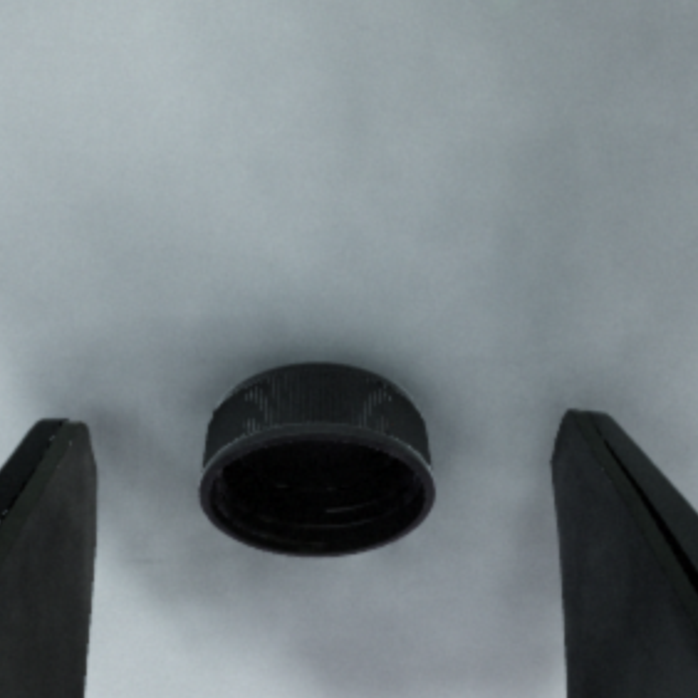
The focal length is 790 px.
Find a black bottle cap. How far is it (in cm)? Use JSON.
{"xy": [352, 449], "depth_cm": 10.8}
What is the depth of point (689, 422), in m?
0.109
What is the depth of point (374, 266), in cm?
8.9
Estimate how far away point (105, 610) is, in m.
0.149
